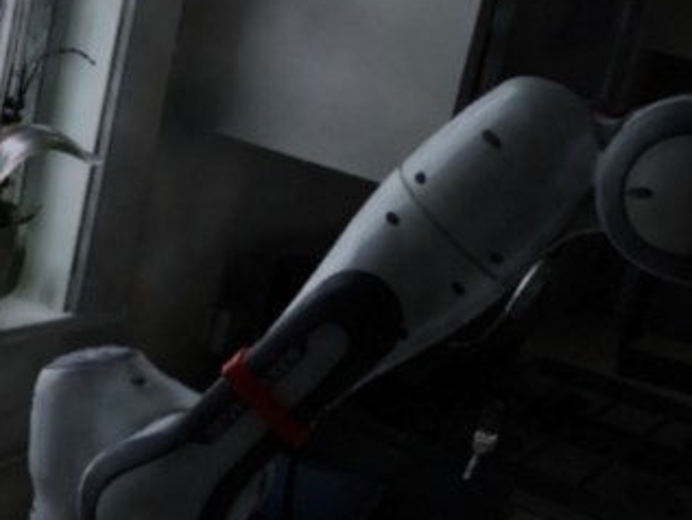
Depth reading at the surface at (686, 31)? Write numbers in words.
nine feet
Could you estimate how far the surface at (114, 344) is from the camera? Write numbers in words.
five feet
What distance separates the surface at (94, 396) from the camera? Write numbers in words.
three feet
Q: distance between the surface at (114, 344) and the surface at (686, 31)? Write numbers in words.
five feet
